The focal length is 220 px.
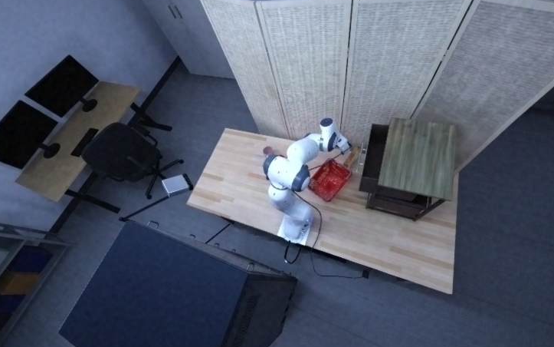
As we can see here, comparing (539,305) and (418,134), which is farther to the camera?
(539,305)

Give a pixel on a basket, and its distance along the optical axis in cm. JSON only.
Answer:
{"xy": [327, 188], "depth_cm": 160.5}

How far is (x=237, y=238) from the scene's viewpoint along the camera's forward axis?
2.392 m

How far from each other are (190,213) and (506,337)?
2990 mm

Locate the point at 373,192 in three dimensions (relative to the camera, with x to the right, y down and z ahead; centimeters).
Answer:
(52.6, 10.1, 121.0)

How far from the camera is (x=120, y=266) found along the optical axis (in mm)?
899

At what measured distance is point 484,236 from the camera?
6.376ft

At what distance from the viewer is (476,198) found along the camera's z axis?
208.3 cm

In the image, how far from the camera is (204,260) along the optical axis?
2.750 ft

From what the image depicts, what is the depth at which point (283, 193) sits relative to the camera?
96.7 centimetres

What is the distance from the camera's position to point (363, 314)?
188.3cm

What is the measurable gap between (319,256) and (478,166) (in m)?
1.810

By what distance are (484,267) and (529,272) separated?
30.2 cm

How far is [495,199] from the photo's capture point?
204.5 cm

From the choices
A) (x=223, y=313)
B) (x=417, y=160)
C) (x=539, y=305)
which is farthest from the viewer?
(x=539, y=305)

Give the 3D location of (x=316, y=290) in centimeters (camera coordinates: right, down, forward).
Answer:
(35.7, 106.2, 203.1)

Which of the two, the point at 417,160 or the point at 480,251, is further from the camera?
the point at 480,251

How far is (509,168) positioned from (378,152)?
1780mm
